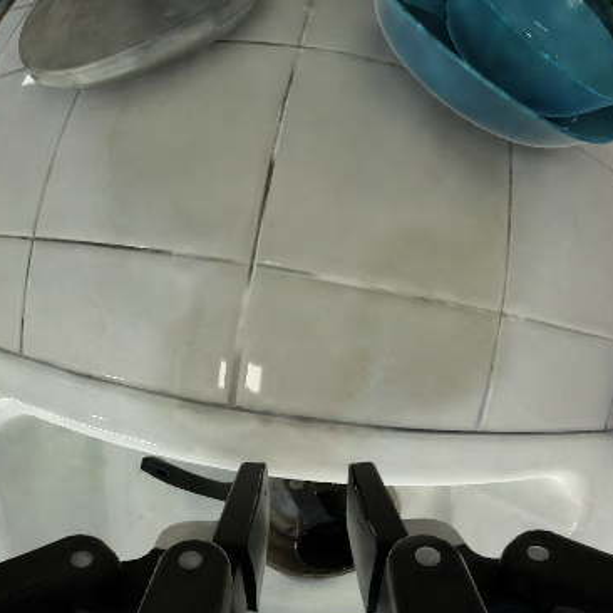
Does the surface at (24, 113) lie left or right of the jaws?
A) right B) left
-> B
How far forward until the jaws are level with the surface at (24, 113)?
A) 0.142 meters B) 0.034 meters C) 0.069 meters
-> B
